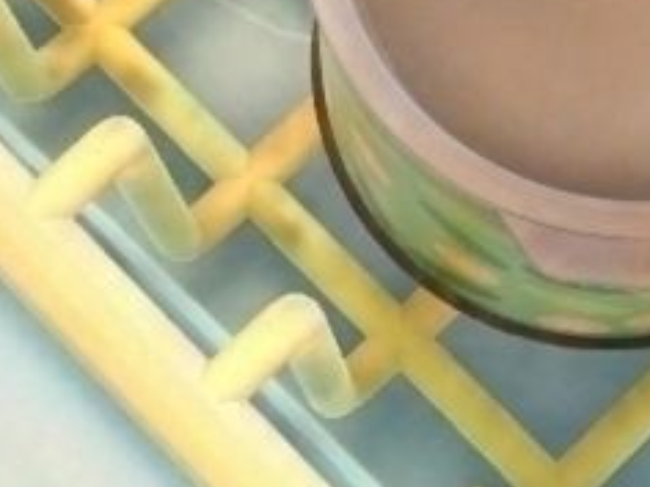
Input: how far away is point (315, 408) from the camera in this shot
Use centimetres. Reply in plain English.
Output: The distance between the lens and point (315, 408) is 34.5 centimeters.
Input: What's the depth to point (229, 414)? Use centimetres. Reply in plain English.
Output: Seen from the camera, point (229, 414) lies at a depth of 29.8 centimeters.
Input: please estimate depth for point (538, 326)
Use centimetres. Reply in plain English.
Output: Point (538, 326) sits 34.7 centimeters from the camera.
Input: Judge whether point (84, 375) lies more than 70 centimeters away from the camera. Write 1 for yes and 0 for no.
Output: 0
